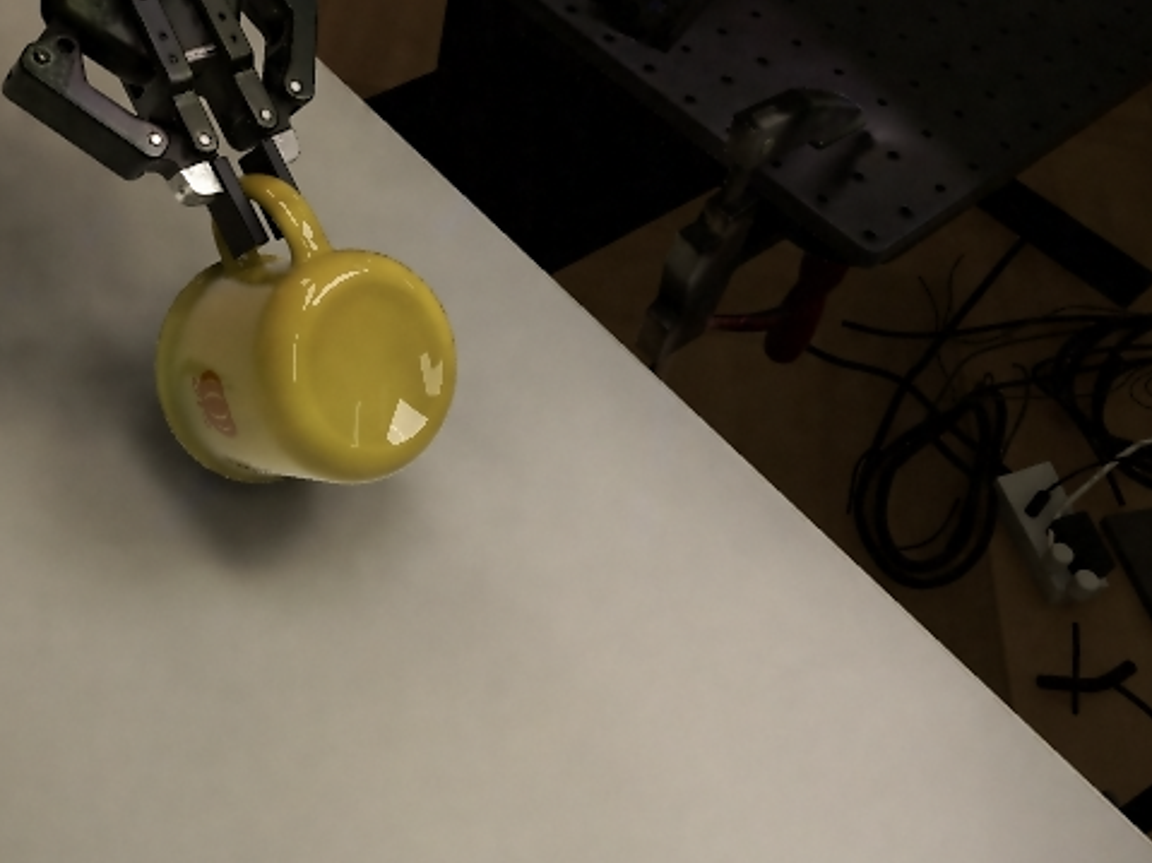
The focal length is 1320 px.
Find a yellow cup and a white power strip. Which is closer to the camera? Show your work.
Yellow cup: pixel (260, 356), depth ≈ 46.8 cm
White power strip: pixel (1069, 556), depth ≈ 142.4 cm
Comparison: 46.8 < 142.4
Answer: yellow cup
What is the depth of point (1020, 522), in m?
1.483
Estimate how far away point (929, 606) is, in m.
1.434
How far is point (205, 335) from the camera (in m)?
0.505
